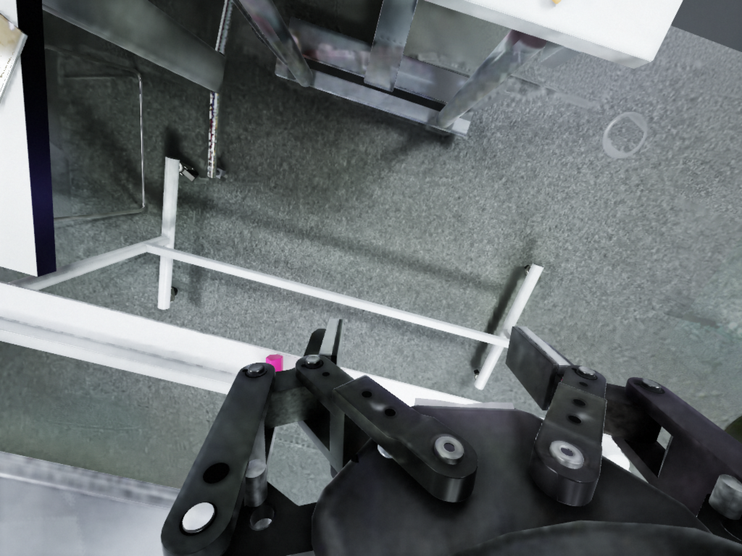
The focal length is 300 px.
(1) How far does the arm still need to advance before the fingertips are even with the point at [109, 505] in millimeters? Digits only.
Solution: 87
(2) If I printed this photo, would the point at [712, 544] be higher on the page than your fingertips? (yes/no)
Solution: No.
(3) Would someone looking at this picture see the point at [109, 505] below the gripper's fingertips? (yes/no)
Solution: Yes.
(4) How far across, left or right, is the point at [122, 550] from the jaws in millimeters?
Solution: left by 268
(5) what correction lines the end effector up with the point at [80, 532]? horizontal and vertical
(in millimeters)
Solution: left by 311, down by 245
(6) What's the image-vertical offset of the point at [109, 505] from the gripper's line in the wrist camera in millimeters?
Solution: down by 245
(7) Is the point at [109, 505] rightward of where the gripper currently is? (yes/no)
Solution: No.
